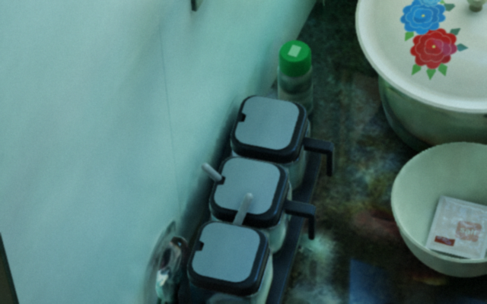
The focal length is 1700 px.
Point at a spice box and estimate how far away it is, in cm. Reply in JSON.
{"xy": [262, 141], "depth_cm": 186.4}
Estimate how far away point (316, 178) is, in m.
1.937
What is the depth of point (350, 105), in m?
2.017
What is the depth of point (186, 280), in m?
1.795
